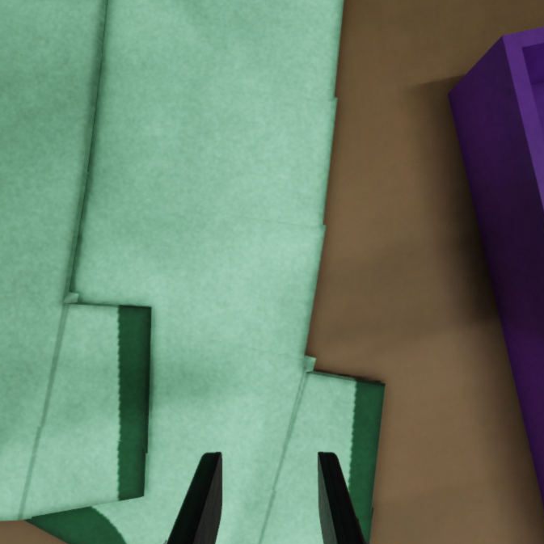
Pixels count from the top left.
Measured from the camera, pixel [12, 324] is 15 cm away.
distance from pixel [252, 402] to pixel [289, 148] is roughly 16 cm
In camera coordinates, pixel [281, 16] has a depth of 15 cm.
